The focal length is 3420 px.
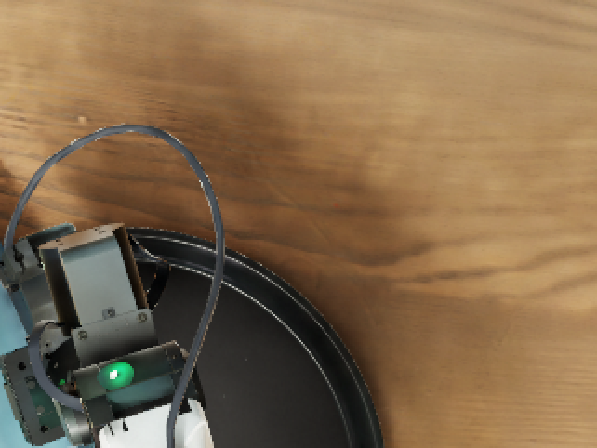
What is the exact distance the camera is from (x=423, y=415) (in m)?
2.399

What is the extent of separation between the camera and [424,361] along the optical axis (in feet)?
7.891

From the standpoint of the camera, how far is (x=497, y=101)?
8.001 feet

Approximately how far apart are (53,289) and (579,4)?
51.2 centimetres

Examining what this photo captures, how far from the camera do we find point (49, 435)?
2.229 metres

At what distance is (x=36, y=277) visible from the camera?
87.63 inches

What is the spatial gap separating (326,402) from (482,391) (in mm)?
111

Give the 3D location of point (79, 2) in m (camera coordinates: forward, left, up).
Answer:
(2.426, 0.156, 0.157)

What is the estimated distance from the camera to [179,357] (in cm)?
207.1

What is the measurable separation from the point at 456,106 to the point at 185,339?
256mm

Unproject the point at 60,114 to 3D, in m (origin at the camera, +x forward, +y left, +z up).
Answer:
(2.412, 0.168, 0.077)

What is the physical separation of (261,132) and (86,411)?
420 millimetres

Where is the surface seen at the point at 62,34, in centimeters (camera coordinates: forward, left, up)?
(242.1, 16.7, 13.4)

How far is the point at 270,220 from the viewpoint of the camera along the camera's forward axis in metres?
2.412

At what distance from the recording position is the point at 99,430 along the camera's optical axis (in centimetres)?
204.4

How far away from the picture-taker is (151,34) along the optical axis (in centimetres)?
242.6
